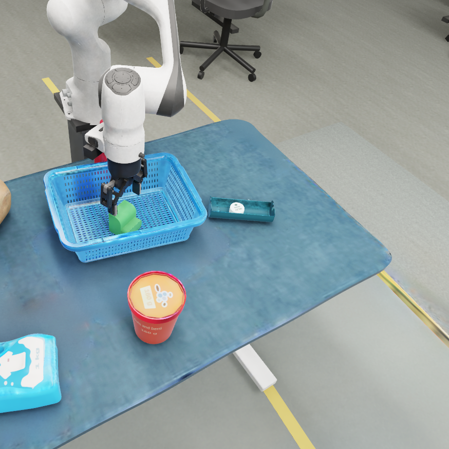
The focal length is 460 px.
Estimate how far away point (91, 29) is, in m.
1.205
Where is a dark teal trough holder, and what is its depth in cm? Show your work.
Position in the image: (218, 207)
Opposite edges: (208, 206), (275, 211)
Apparent size = √((275 - 208)² + (211 - 206)²) = 67 px
True size ≈ 18.1 cm
Depth = focal length × true size / apparent size = 460 × 18.1 / 67 = 124.3 cm
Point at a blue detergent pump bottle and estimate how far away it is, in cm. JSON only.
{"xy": [9, 379], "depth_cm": 80.2}
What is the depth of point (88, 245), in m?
0.988
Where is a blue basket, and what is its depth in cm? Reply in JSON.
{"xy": [72, 244], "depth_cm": 98.3}
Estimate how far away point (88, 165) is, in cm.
116.2
